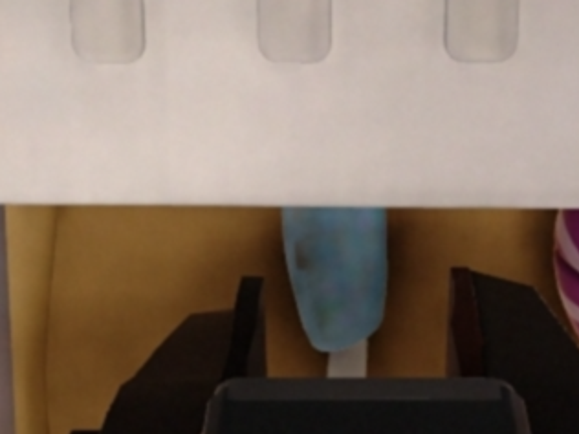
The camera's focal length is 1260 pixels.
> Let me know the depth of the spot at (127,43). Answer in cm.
approximately 12.2 centimetres
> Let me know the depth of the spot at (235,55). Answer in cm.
approximately 12.2 centimetres
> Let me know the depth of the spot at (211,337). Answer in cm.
approximately 17.0 centimetres
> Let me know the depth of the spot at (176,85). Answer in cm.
approximately 12.4 centimetres
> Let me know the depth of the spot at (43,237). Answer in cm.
approximately 22.5 centimetres
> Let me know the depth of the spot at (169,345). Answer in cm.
approximately 16.7 centimetres
